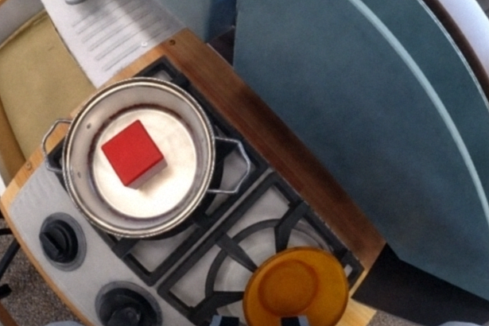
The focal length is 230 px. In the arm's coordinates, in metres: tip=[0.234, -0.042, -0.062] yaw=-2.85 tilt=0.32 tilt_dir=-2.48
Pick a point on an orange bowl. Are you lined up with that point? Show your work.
Orange bowl: at (274, 296)
Spot straight below the gripper: (249, 309)
Offset right in the picture: about 0.024 m
Offset up in the picture: about 0.001 m
Picture right, in the arm's axes = (cos(yaw), sin(yaw)) = (cos(-2.85), sin(-2.85)) = (-0.958, -0.287)
Picture up, in the arm's axes = (-sin(yaw), cos(yaw)) = (0.287, -0.958)
Move = offset right * picture right + offset up * picture up = 0.024 * (-0.958, -0.287) + 0.001 * (0.287, -0.958) = (-0.023, -0.008) m
New position = tip + move = (0.234, -0.042) + (-0.023, -0.008) = (0.211, -0.050) m
Length of the move = sqrt((-0.023)^2 + (-0.008)^2) = 0.024 m
Lined up (within 0.02 m)? 0.024 >= 0.02, so no
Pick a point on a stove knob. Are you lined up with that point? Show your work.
Stove knob: at (60, 233)
Spot straight below the gripper: (249, 309)
Offset right in the picture: about -0.142 m
Offset up in the picture: about 0.044 m
Picture right, in the arm's axes = (cos(yaw), sin(yaw)) = (cos(-2.85), sin(-2.85)) = (-0.958, -0.287)
Picture up, in the arm's axes = (-sin(yaw), cos(yaw)) = (0.287, -0.958)
Move = offset right * picture right + offset up * picture up = -0.142 * (-0.958, -0.287) + 0.044 * (0.287, -0.958) = (0.149, -0.001) m
New position = tip + move = (0.234, -0.042) + (0.149, -0.001) = (0.383, -0.043) m
Length of the move = sqrt(0.149^2 + (-0.001)^2) = 0.149 m
Lined up (within 0.02 m)? 0.149 >= 0.02, so no
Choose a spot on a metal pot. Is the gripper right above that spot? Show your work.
Metal pot: at (167, 110)
Spot straight below the gripper: (249, 309)
Offset right in the picture: about -0.060 m
Offset up in the picture: about 0.139 m
Picture right, in the arm's axes = (cos(yaw), sin(yaw)) = (cos(-2.85), sin(-2.85)) = (-0.958, -0.287)
Picture up, in the arm's axes = (-sin(yaw), cos(yaw)) = (0.287, -0.958)
Move = offset right * picture right + offset up * picture up = -0.060 * (-0.958, -0.287) + 0.139 * (0.287, -0.958) = (0.097, -0.116) m
New position = tip + move = (0.234, -0.042) + (0.097, -0.116) = (0.331, -0.158) m
Length of the move = sqrt(0.097^2 + (-0.116)^2) = 0.151 m
Lined up (within 0.02 m)? 0.151 >= 0.02, so no
